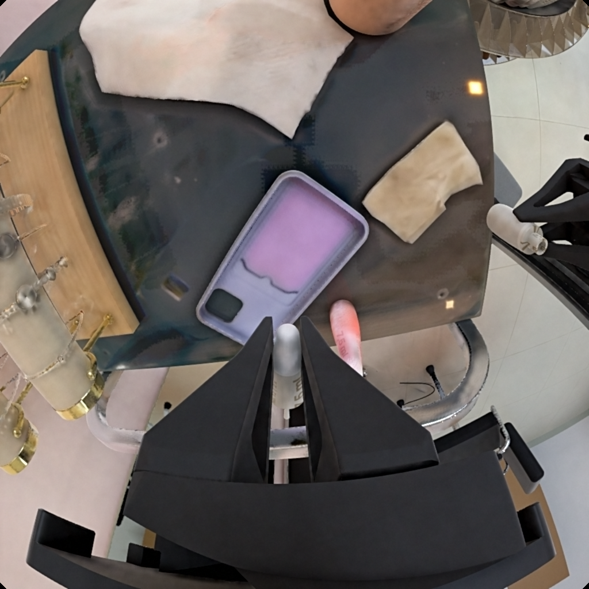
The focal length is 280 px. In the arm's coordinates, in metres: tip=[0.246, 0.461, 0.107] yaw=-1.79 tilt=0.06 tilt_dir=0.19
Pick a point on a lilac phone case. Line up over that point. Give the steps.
Lilac phone case: at (303, 216)
Where the gripper would land: (289, 235)
Error right in the image ≈ 0.010 m
Error up in the image ≈ 0.015 m
Image right, in the arm's axes = (cos(yaw), sin(yaw)) = (cos(-1.79), sin(-1.79)) = (-0.217, -0.976)
Image up, in the arm's axes = (-sin(yaw), cos(yaw)) = (0.976, -0.217)
Move = error right × image right + error up × image up = 0.010 × (-0.217, -0.976) + 0.015 × (0.976, -0.217) = (0.012, -0.013) m
Goal = tip + move = (0.246, 0.461) + (0.012, -0.013) = (0.258, 0.448) m
Distance to move = √(0.012² + (-0.013)²) = 0.018 m
Lined up already (within 0.02 m)? 0.018 < 0.02, so yes
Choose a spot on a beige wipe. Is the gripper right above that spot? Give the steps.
Beige wipe: at (394, 200)
Where the gripper would land: (289, 235)
Error right in the image ≈ 0.075 m
Error up in the image ≈ 0.030 m
Image right, in the arm's axes = (cos(yaw), sin(yaw)) = (cos(-1.79), sin(-1.79)) = (-0.217, -0.976)
Image up, in the arm's axes = (-sin(yaw), cos(yaw)) = (0.976, -0.217)
Move = error right × image right + error up × image up = 0.075 × (-0.217, -0.976) + 0.030 × (0.976, -0.217) = (0.013, -0.080) m
Goal = tip + move = (0.246, 0.461) + (0.013, -0.080) = (0.259, 0.381) m
Distance to move = √(0.013² + (-0.080)²) = 0.081 m
Lined up (within 0.02 m)? 0.081 ≥ 0.02, so no
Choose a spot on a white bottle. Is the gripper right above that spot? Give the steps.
White bottle: at (528, 243)
Where the gripper would land: (289, 235)
Error right in the image ≈ 0.145 m
Error up in the image ≈ 0.031 m (measured in the arm's xy plane; from this camera angle, the point appears below the landing spot)
Image right, in the arm's axes = (cos(yaw), sin(yaw)) = (cos(-1.79), sin(-1.79)) = (-0.217, -0.976)
Image up, in the arm's axes = (-sin(yaw), cos(yaw)) = (0.976, -0.217)
Move = error right × image right + error up × image up = 0.145 × (-0.217, -0.976) + 0.031 × (0.976, -0.217) = (-0.001, -0.148) m
Goal = tip + move = (0.246, 0.461) + (-0.001, -0.148) = (0.245, 0.313) m
Distance to move = √((-0.001)² + (-0.148)²) = 0.148 m
Lined up (within 0.02 m)? 0.148 ≥ 0.02, so no
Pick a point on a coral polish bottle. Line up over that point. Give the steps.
Coral polish bottle: at (342, 322)
Where the gripper would land: (289, 235)
Error right in the image ≈ 0.040 m
Error up in the image ≈ -0.059 m
Image right, in the arm's axes = (cos(yaw), sin(yaw)) = (cos(-1.79), sin(-1.79)) = (-0.217, -0.976)
Image up, in the arm's axes = (-sin(yaw), cos(yaw)) = (0.976, -0.217)
Move = error right × image right + error up × image up = 0.040 × (-0.217, -0.976) + (-0.059) × (0.976, -0.217) = (-0.066, -0.026) m
Goal = tip + move = (0.246, 0.461) + (-0.066, -0.026) = (0.180, 0.435) m
Distance to move = √((-0.066)² + (-0.026)²) = 0.071 m
Lined up already (within 0.02 m)? 0.071 ≥ 0.02, so no
